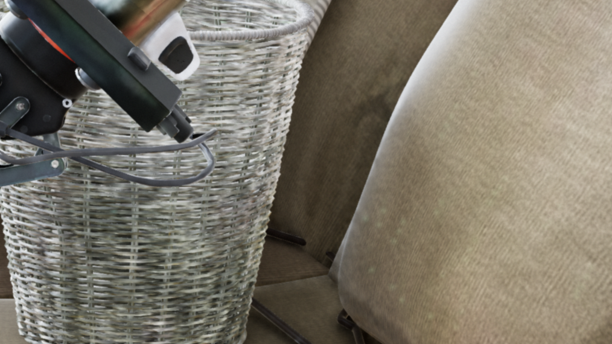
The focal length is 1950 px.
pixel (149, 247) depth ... 1.50 m
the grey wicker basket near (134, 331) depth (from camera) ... 1.60 m
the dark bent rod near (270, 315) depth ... 1.64 m
